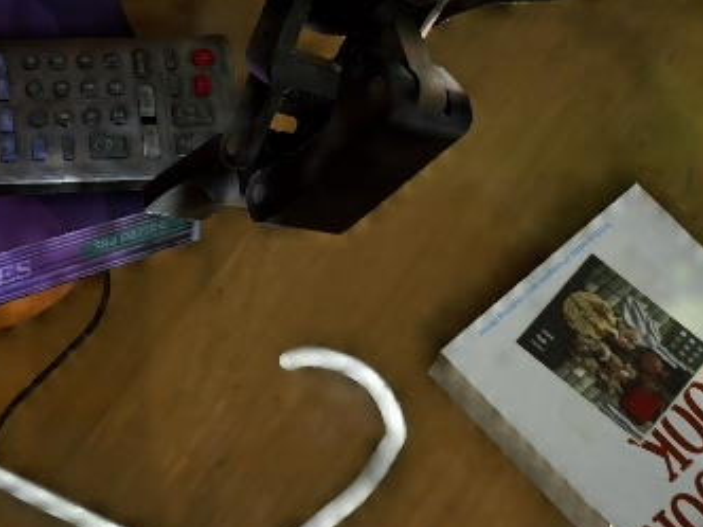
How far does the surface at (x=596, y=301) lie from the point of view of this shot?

31.3 inches

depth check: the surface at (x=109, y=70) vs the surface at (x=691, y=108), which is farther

The surface at (x=691, y=108)

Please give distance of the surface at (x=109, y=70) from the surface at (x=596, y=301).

7.8 inches

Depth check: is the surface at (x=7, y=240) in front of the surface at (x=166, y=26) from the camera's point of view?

Yes

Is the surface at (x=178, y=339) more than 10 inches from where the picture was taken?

Yes

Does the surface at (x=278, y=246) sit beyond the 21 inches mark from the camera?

Yes

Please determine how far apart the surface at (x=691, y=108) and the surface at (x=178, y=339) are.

8.7 inches

